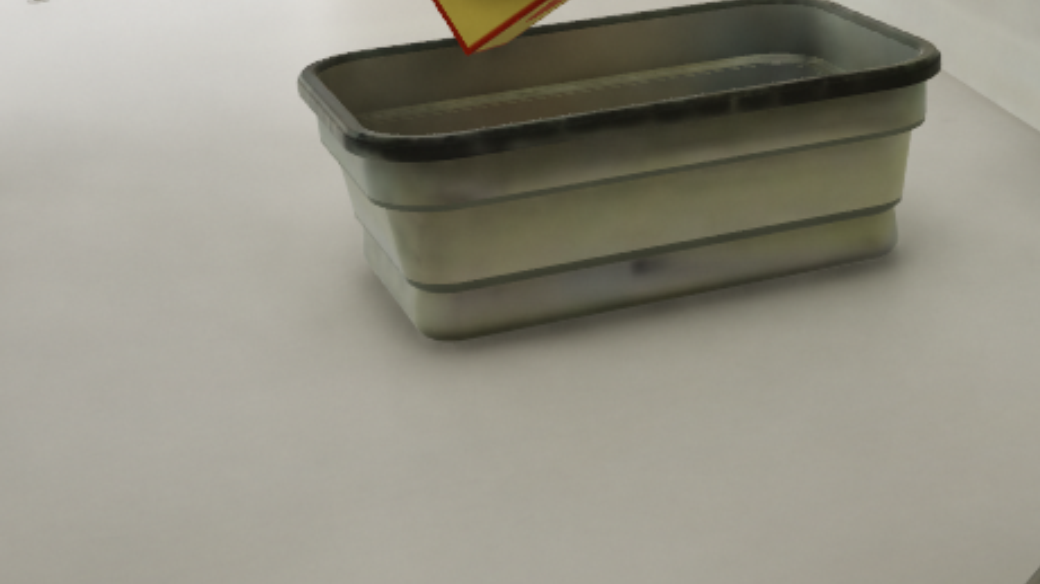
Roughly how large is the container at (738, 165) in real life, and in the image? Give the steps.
Real size ≈ 16.0 cm
Edge pixels: (352, 203), (922, 122)
Apparent size = √((922 - 352)² + (203 - 122)²) = 576 px
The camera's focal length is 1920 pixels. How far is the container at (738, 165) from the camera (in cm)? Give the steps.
Distance = focal length · real size / apparent size = 1920 · 16.0 / 576 = 53.3 cm
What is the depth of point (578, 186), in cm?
50.3
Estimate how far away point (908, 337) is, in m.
0.50
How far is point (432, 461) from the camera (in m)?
0.45
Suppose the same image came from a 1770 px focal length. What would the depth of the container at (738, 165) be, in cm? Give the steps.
Distance = focal length · real size / apparent size = 1770 · 16.0 / 576 = 49.2 cm
